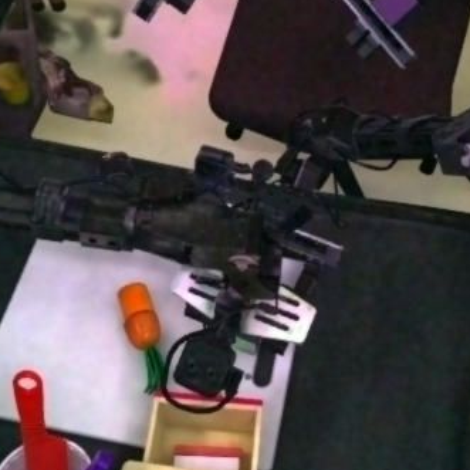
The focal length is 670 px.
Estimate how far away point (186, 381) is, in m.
0.628
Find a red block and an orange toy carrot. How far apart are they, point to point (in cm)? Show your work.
Red block: at (216, 453), depth ~ 72.4 cm
Orange toy carrot: at (144, 324), depth ~ 78.7 cm
Gap in the image plane ~ 16.0 cm
Depth gap = 78.7 - 72.4 = 6.3 cm
Distance = sqrt(gap in the image plane**2 + depth gap**2) = sqrt(16.0**2 + 6.3**2) = 17.2 cm
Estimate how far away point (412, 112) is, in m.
1.270
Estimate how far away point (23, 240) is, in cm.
89.1
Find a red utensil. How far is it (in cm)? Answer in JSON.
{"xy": [41, 460], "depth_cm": 65.7}
